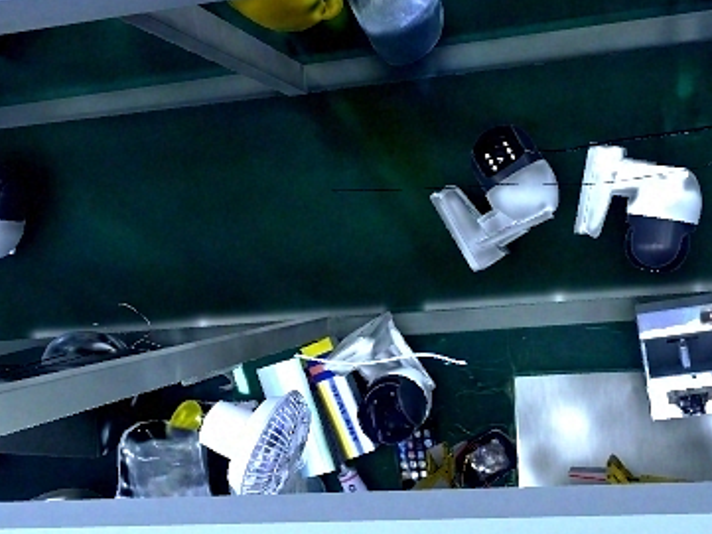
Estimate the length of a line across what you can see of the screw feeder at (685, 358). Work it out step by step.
Real span ≈ 19.0 cm
Opposite edges: (677, 299), (693, 415)
Span in the image = sqrt((693 - 677)^2 + (415 - 299)^2) = 117 px
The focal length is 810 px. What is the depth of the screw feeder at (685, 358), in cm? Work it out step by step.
Distance = focal length * real span / span in the image = 810 * 19.0 / 117 = 131.5 cm
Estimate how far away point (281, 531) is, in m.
0.336
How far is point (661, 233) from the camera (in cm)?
124.6
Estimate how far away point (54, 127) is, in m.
1.531
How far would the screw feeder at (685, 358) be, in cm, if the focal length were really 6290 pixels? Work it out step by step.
Distance = focal length * real span / span in the image = 6290 * 19.0 / 117 = 1021.5 cm
